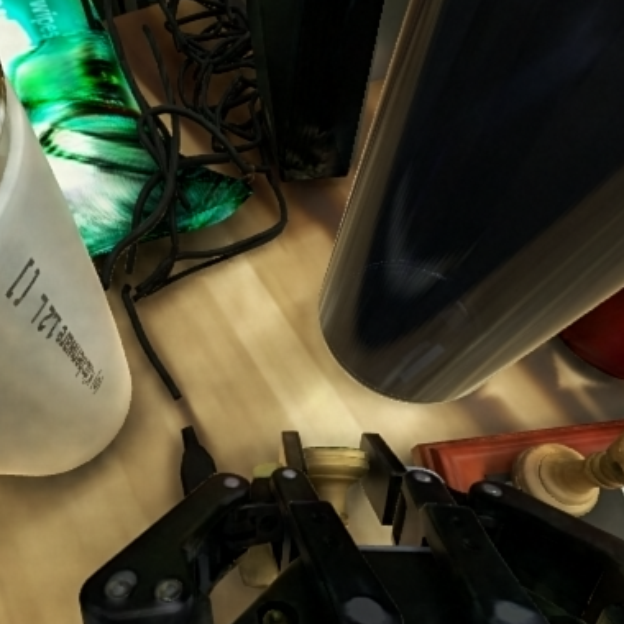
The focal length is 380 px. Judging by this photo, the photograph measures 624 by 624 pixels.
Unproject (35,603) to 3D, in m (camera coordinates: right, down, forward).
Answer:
(-0.111, 0.116, 0.108)

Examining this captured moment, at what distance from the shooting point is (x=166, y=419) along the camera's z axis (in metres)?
0.163

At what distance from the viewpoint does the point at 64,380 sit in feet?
0.311

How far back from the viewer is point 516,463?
0.512 ft

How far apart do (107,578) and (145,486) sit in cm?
9.5

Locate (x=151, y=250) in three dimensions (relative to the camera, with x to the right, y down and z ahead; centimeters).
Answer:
(-9.3, -2.7, 21.8)

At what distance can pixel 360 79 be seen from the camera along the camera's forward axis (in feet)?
0.729

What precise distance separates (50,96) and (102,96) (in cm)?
2.7

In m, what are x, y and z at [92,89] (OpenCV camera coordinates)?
(-0.125, -0.111, 0.233)

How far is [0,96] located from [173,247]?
12.2 cm

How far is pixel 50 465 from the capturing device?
0.117m

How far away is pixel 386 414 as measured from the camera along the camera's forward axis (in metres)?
0.184

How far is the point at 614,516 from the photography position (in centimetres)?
15.5

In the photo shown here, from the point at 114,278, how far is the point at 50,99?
9.3cm

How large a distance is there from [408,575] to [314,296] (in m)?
0.155

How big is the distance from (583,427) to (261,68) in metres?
0.222

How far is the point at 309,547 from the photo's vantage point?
0.072 m

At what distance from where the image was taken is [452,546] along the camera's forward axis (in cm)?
7.8
